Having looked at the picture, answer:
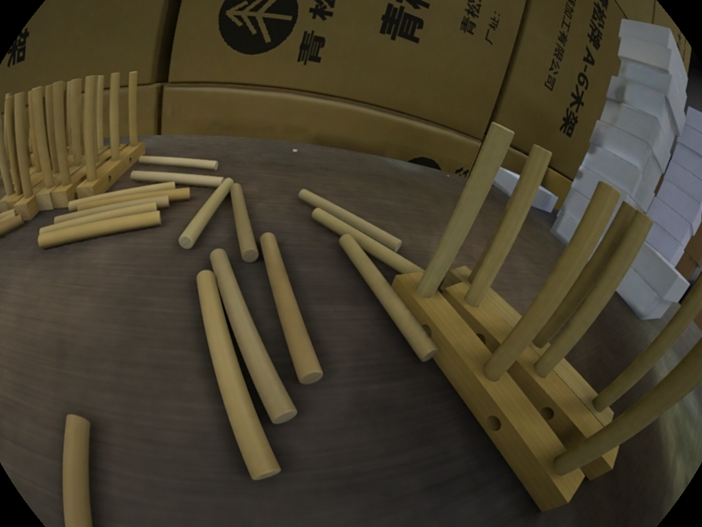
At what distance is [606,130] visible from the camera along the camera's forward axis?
0.833 ft

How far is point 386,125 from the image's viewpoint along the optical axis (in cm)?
44.2

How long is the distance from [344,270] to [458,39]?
48.8cm

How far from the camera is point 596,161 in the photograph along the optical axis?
0.928 feet

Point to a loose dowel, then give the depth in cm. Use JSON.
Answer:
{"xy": [376, 285], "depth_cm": 14.4}

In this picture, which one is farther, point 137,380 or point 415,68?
point 415,68

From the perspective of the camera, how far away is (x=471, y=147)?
0.500 meters

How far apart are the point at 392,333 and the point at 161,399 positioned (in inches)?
4.10

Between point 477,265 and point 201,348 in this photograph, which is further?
point 477,265

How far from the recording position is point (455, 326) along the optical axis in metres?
0.121

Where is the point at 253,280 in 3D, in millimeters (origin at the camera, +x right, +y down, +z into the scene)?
(-49, 9, 135)

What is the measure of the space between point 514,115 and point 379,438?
63.9 cm

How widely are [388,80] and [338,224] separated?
35.2cm

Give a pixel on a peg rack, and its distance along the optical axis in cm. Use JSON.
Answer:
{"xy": [573, 379], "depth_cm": 10.5}

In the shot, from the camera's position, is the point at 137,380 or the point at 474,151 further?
the point at 474,151

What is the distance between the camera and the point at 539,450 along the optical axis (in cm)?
7.2

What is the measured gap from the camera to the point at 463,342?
113 millimetres

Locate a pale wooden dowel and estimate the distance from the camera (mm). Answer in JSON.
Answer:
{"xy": [83, 426], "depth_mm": 48}

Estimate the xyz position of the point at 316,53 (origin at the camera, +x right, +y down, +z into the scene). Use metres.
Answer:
(-0.053, -0.322, 0.342)

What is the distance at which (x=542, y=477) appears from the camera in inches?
2.54
